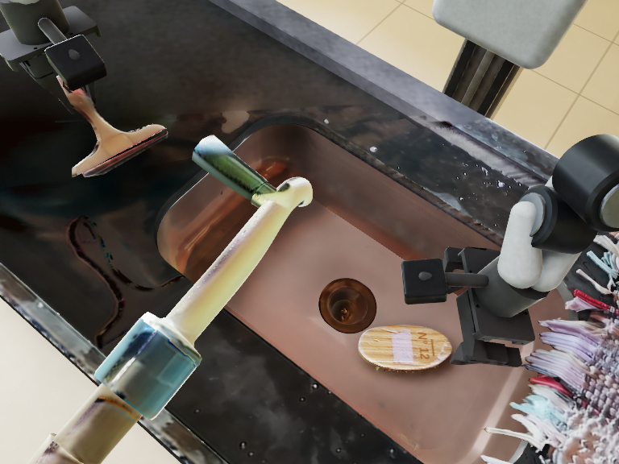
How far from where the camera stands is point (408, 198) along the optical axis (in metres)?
0.67

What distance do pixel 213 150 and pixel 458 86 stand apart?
663 millimetres

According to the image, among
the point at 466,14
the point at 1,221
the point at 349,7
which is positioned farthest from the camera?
the point at 349,7

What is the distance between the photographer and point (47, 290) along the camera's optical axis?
523 millimetres

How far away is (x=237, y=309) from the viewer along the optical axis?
666 mm

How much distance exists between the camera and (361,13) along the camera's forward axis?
6.810 ft

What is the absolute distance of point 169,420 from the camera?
1.298 feet

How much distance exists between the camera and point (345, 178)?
28.91 inches

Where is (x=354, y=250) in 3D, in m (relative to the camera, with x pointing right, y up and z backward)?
(0.070, -0.029, -0.733)

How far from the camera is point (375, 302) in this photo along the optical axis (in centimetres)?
70.4

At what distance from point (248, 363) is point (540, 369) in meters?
0.33

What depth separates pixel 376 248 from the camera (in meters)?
0.73

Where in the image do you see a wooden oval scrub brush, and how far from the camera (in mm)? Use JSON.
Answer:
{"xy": [403, 341], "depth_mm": 641}

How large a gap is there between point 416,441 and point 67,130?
2.037 feet

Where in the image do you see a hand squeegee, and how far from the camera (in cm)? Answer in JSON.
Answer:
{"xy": [116, 138], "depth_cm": 57.2}

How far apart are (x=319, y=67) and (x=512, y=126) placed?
1330 millimetres

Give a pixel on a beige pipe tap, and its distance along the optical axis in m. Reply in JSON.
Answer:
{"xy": [150, 375], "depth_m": 0.234}

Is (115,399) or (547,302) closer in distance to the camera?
(115,399)

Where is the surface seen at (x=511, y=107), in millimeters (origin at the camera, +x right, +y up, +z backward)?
(806, 497, -1859)

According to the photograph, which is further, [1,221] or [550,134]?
[550,134]
